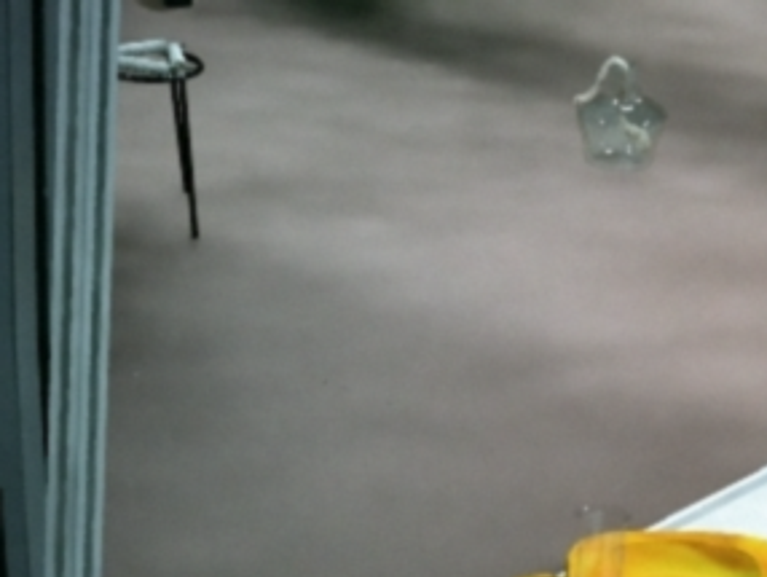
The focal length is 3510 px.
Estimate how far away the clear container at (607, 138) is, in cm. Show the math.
Physical size: about 9.8 cm
Edge pixels: (609, 59), (632, 171)
Size in pixels = sqrt((632 - 609)^2 + (171 - 59)^2) = 114 px
Distance from the camera = focal length * physical size / size in pixels = 3510 * 9.8 / 114 = 301.7 cm
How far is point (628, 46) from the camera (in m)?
3.37
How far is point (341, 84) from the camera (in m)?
3.19
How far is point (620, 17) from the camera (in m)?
3.47
